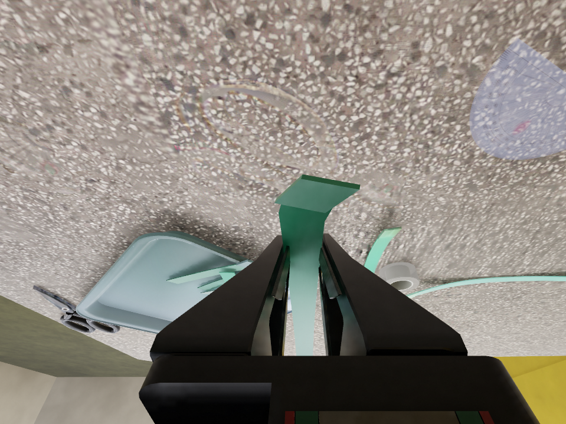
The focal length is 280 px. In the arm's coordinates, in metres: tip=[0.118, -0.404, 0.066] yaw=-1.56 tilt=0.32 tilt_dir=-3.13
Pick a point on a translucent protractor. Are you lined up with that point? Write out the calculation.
Translucent protractor: at (540, 111)
Going straight down, the gripper lands at: (303, 144)
Gap right in the picture: about 0.141 m
Gap up in the picture: about 0.024 m
Picture right, in the arm's axes = (cos(yaw), sin(yaw)) = (cos(-1.56), sin(-1.56)) = (0.011, -1.000)
Picture up, in the arm's axes = (-sin(yaw), cos(yaw)) = (1.000, 0.011)
Move = gap right * picture right + gap up * picture up = 0.141 * (0.011, -1.000) + 0.024 * (1.000, 0.011) = (0.026, -0.141) m
Goal = tip + move = (0.118, -0.404) + (0.026, -0.141) = (0.144, -0.545) m
Length of the move = sqrt(0.026^2 + (-0.141)^2) = 0.143 m
Lined up (within 0.02 m)? 0.143 >= 0.02, so no
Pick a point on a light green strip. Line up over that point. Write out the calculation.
Light green strip: at (477, 281)
Going straight down, the gripper lands at: (303, 144)
Gap right in the picture: about 0.213 m
Gap up in the picture: about -0.202 m
Picture right, in the arm's axes = (cos(yaw), sin(yaw)) = (cos(-1.56), sin(-1.56)) = (0.011, -1.000)
Picture up, in the arm's axes = (-sin(yaw), cos(yaw)) = (1.000, 0.011)
Move = gap right * picture right + gap up * picture up = 0.213 * (0.011, -1.000) + (-0.202) * (1.000, 0.011) = (-0.200, -0.215) m
Goal = tip + move = (0.118, -0.404) + (-0.200, -0.215) = (-0.082, -0.619) m
Length of the move = sqrt((-0.200)^2 + (-0.215)^2) = 0.294 m
Lined up already (within 0.02 m)? 0.294 >= 0.02, so no
